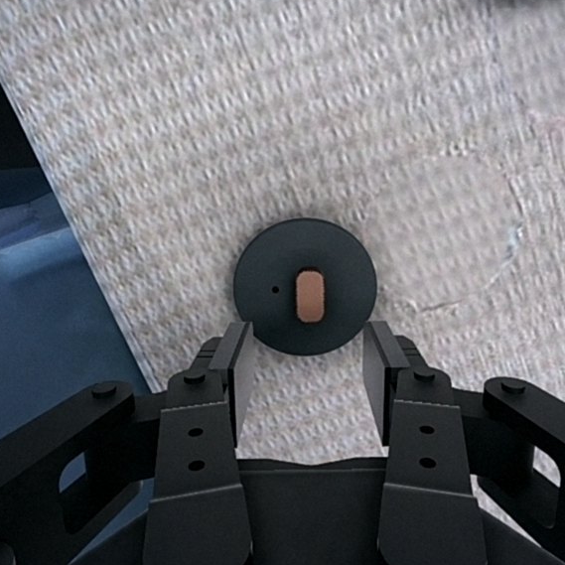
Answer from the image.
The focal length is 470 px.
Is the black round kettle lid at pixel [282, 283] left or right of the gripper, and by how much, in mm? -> Probably 10 mm left.
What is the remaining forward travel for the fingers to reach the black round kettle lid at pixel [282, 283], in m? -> 0.050 m.
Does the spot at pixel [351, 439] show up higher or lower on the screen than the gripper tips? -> In the frame, the spot at pixel [351, 439] appears lower than the gripper tips.
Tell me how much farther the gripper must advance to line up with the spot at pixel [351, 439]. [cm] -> Roughly 6.3 cm ahead of the tips.
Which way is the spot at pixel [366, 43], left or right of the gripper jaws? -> The answer is right.
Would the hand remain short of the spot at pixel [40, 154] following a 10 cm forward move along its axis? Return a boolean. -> false
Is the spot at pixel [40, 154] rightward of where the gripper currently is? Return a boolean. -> false
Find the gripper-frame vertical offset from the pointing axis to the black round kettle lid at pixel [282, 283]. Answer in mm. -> It's 10 mm up.
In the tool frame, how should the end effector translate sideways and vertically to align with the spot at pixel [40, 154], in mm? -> The gripper should go 110 mm left and 62 mm up.
